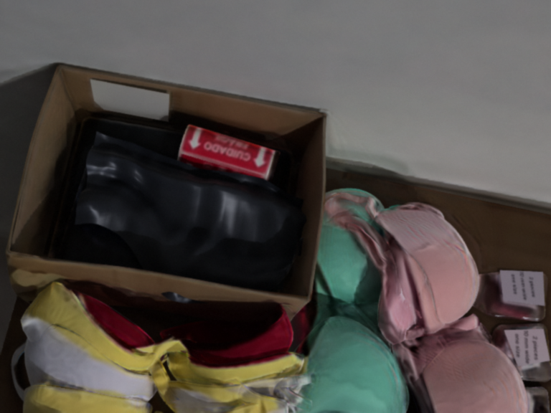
Operator: How far is the pale pink bras located at (413,320) away from the black plastic packet located at (261,237) (millimetres)? Leave out the unit.
Robot: 208
Operator: Straight-line distance, pixel (417,363) to pixel (295,221) (millimetres)? Leave out the unit.
Robot: 213
Operator: How far is pixel (244,158) located from pixel (251,270) (millimetres)? Leave out the unit.
Robot: 130
Operator: Find the distance between pixel (260,411) and pixel (227,115). [millimetres] Leave out the unit.
Robot: 339
Operator: how far away is the pale pink bras located at (413,320) from the camera in this shot
[millimetres] Leave out the unit.
Robot: 724
